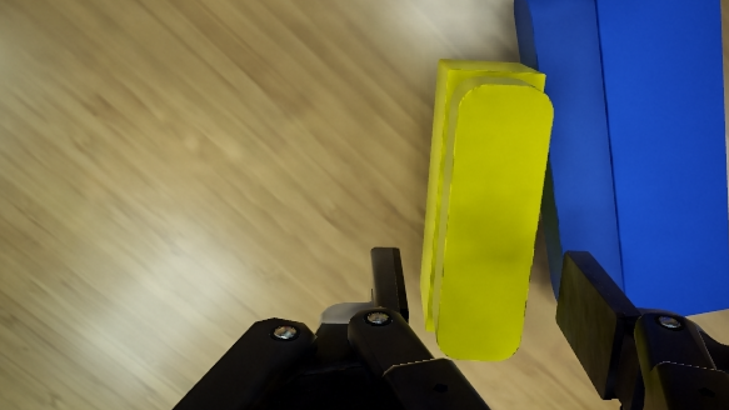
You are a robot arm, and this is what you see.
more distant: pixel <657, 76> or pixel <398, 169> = pixel <398, 169>
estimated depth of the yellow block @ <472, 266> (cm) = 19.1
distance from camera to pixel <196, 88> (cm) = 23.5
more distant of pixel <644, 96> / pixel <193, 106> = pixel <193, 106>
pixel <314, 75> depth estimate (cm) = 23.2
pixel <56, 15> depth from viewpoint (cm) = 22.8
